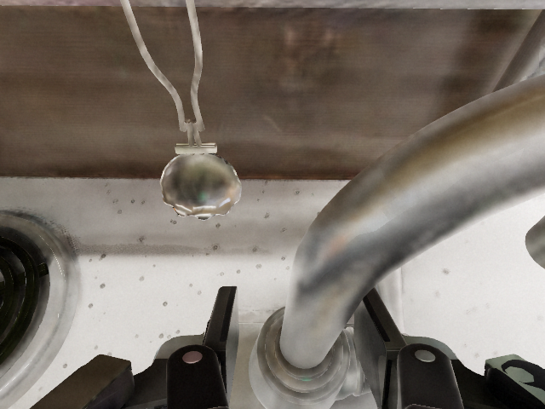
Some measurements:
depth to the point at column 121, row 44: 0.199 metres
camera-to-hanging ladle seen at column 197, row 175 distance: 0.191 metres
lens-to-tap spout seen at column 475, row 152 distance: 0.057 metres
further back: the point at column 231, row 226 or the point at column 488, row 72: The point at column 231, row 226
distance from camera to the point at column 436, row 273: 0.247 metres
